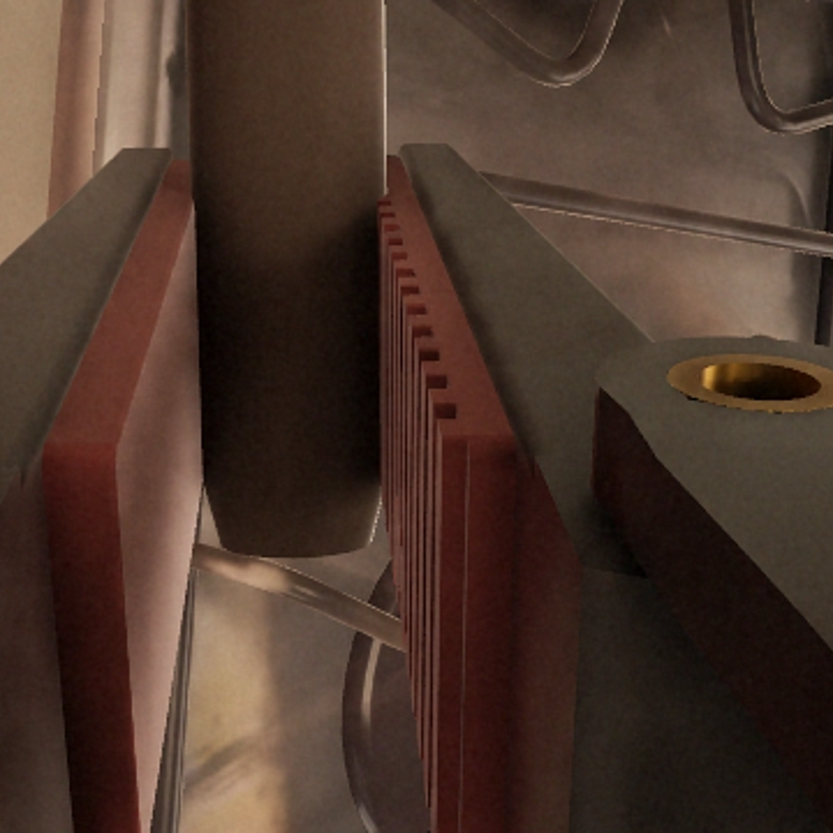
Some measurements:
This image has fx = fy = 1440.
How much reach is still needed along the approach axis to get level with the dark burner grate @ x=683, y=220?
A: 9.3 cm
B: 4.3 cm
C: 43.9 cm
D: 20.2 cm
D
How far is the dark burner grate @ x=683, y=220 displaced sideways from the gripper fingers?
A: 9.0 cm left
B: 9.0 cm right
B
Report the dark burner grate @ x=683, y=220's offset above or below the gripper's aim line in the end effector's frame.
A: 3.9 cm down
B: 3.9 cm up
A
